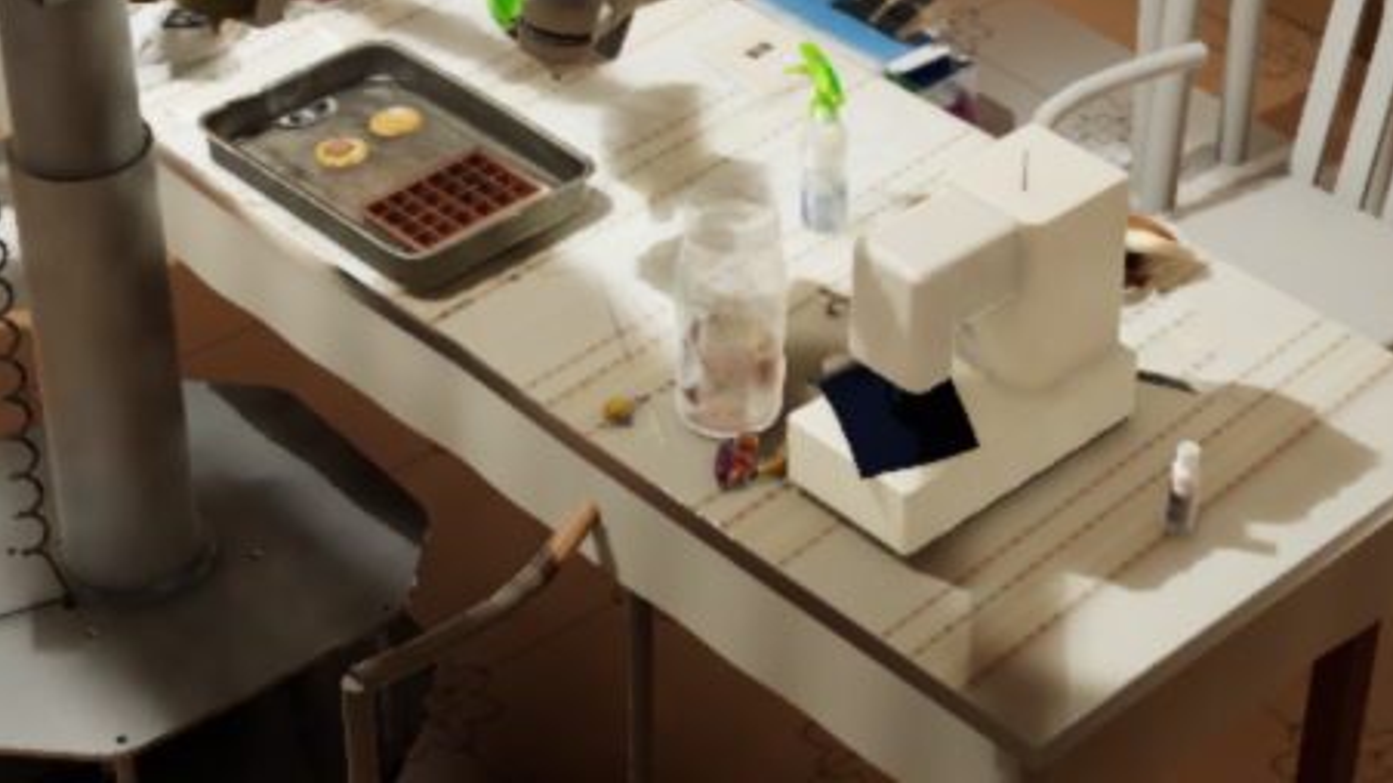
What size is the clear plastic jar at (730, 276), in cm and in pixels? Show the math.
True size ≈ 27.1 cm
Endpoints: (730, 178), (730, 436)
Apparent size = 436 - 178 = 258 px
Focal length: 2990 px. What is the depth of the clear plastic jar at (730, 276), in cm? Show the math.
Depth = focal length * true size / apparent size = 2990 * 27.1 / 258 = 314.1 cm
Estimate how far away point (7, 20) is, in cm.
306.2
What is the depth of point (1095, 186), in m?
2.97
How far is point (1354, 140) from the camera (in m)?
4.00
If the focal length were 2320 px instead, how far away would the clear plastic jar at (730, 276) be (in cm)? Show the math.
Depth = focal length * true size / apparent size = 2320 * 27.1 / 258 = 243.7 cm
